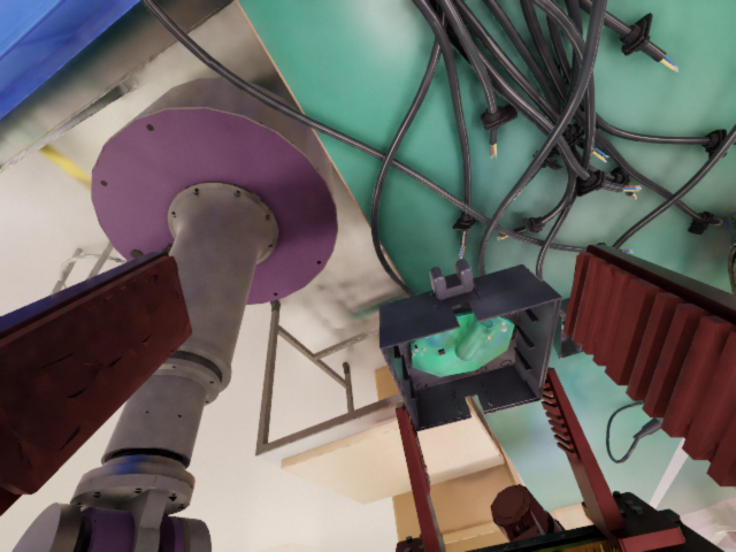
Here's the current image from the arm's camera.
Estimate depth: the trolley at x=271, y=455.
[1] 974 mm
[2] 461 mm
[1] 974 mm
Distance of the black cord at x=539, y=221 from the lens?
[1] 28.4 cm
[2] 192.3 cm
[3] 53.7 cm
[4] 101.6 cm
[1] 28.4 cm
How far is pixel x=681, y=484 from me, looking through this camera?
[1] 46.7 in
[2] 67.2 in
[1] 46.7 in
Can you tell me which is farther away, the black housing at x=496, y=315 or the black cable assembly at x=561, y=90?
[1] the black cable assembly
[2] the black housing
[1] the black cable assembly
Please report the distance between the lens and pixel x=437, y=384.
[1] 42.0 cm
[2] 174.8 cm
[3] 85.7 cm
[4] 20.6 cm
[4] 20.6 cm
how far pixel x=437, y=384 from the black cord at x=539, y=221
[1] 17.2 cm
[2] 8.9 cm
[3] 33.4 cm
[1] 17.2 cm
